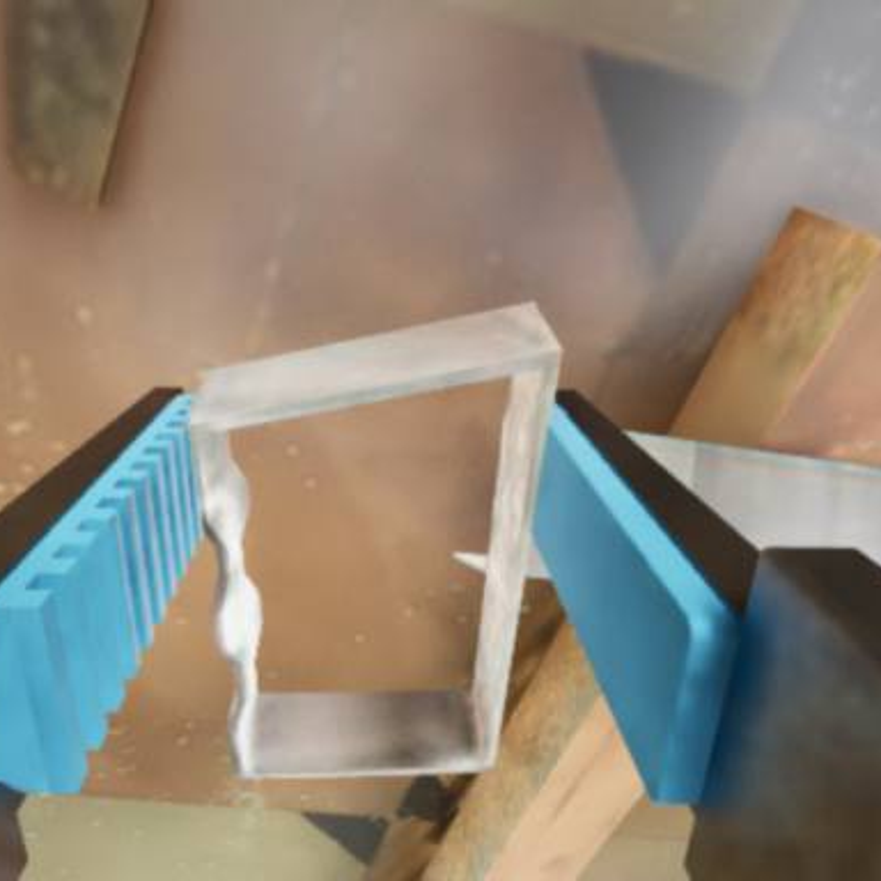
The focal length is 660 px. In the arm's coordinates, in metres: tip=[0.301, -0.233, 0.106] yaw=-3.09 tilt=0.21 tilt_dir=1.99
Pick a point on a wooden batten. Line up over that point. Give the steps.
Wooden batten: pixel (788, 359)
Spot straight below the gripper: (341, 253)
Error right in the image: about 0.107 m
Error up in the image: about -0.020 m
Image right, in the arm's axes = (cos(yaw), sin(yaw)) = (cos(-3.09), sin(-3.09)) = (-0.999, -0.052)
Image up, in the arm's axes = (-sin(yaw), cos(yaw)) = (0.052, -0.999)
Move = error right * image right + error up * image up = 0.107 * (-0.999, -0.052) + (-0.020) * (0.052, -0.999) = (-0.108, 0.014) m
Target = tip + move = (0.301, -0.233) + (-0.108, 0.014) = (0.193, -0.219) m
Distance to move = sqrt((-0.108)^2 + 0.014^2) = 0.109 m
Lined up already (within 0.02 m)? 0.109 >= 0.02, so no
